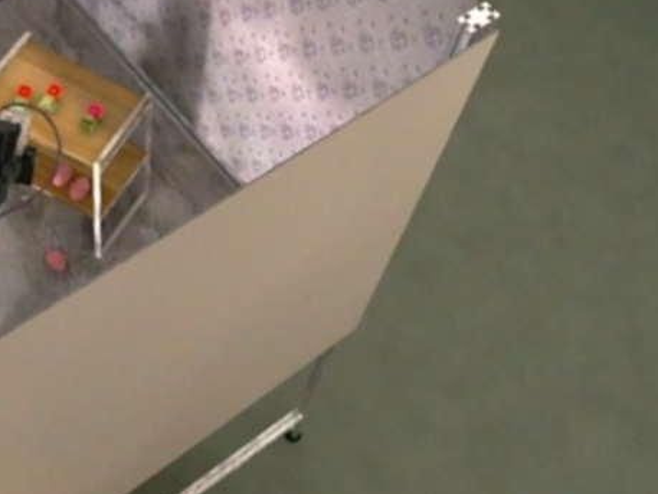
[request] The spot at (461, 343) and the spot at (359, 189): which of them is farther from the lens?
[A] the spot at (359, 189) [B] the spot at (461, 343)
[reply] B
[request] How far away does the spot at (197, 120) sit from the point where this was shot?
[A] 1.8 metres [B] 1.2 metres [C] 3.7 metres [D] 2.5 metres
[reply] D
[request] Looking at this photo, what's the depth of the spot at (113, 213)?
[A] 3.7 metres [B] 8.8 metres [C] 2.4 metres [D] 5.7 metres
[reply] C
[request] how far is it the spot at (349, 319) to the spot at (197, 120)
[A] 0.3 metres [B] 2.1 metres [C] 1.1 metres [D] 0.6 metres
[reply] D
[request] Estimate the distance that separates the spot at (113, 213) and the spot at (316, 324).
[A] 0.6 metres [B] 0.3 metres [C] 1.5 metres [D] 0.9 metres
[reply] A
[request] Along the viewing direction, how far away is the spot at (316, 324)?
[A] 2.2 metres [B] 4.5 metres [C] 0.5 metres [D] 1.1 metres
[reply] A
